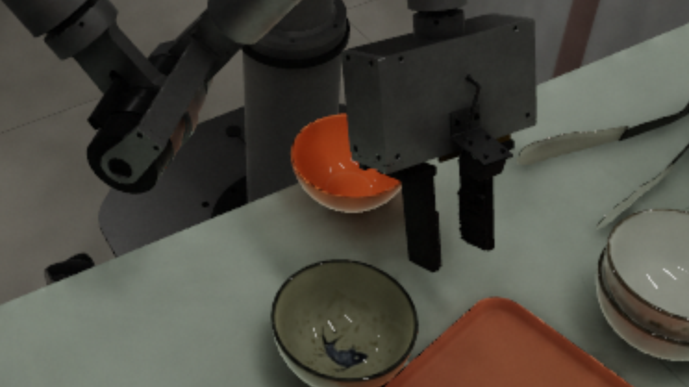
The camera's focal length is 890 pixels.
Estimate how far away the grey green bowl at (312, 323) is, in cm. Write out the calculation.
Physical size ≈ 11.6 cm
Edges: (292, 274), (394, 375)
Apparent size = √((394 - 292)² + (375 - 274)²) = 144 px
Depth = focal length × physical size / apparent size = 890 × 11.6 / 144 = 71.7 cm
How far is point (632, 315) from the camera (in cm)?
68.6
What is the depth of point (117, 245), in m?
1.383
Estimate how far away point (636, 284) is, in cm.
73.4
